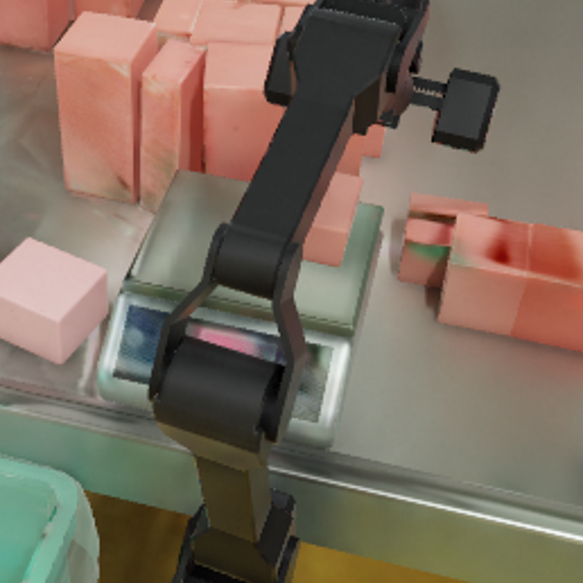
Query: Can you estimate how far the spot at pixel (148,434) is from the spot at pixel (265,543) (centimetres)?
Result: 23.9
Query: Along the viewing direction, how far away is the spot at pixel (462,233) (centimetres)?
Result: 120.4
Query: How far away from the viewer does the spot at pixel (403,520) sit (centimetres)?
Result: 105.0
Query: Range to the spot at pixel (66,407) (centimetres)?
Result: 107.2
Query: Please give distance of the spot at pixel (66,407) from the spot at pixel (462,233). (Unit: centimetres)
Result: 45.0
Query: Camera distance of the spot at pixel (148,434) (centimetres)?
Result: 105.7
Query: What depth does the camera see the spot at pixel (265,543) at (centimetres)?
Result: 85.5
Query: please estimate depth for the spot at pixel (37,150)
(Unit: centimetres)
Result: 139.9
